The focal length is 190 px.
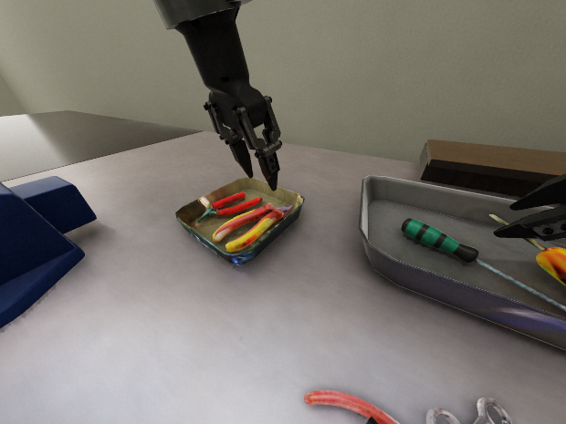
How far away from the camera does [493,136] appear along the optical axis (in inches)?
23.29

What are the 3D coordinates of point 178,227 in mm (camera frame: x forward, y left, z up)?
(349, 186, -28)

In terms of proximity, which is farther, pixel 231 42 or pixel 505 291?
pixel 505 291

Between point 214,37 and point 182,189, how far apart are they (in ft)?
1.20

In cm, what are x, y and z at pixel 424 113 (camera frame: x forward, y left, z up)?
(64.7, -47.4, 33.0)

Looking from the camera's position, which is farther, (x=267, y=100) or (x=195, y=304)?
(x=195, y=304)

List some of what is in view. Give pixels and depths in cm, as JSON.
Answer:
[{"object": "orange handled screwdriver", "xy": [560, 257], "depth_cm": 22.6}, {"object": "small green screwdriver", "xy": [423, 234], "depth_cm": 28.9}, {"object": "thin red pliers", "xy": [386, 420], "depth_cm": 14.0}]

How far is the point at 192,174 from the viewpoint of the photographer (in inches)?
21.29

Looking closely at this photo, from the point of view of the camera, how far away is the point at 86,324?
21.2 cm

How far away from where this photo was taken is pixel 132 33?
1100 mm

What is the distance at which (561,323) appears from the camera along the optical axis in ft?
0.53

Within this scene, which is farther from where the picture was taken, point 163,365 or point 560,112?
point 560,112

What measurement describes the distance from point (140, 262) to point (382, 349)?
325mm

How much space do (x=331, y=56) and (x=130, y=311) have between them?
2.929ft

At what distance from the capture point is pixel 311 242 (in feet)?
1.03

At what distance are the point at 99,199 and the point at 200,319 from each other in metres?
0.41

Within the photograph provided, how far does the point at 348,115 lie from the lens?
0.76 meters

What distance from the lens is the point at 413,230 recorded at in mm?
298
